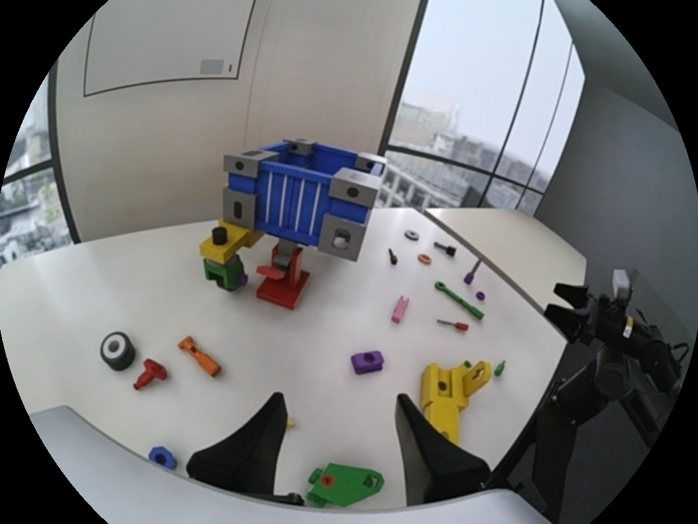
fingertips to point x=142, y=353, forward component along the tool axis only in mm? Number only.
110
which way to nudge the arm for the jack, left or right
left
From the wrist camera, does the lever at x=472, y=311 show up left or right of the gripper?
right
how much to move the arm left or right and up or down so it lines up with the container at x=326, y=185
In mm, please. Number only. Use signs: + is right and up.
(-25, +144)
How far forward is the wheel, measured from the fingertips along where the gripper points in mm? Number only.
92
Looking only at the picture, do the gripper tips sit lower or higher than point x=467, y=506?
higher
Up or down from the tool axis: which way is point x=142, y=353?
down
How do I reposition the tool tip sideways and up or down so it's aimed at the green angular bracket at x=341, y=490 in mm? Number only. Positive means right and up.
(-2, -141)
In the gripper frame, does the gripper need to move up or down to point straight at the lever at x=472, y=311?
down
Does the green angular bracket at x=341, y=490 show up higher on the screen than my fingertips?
no
